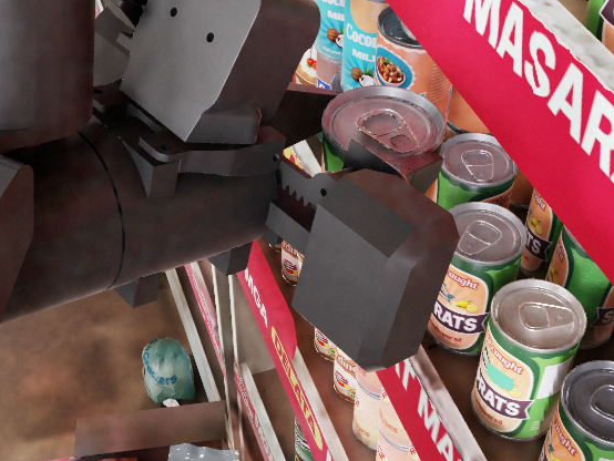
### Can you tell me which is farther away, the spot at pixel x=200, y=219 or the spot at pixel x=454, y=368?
the spot at pixel x=454, y=368

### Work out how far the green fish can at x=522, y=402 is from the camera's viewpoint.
approximately 542 mm

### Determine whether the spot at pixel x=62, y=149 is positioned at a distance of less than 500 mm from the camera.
yep

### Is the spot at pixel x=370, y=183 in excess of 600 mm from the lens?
nope

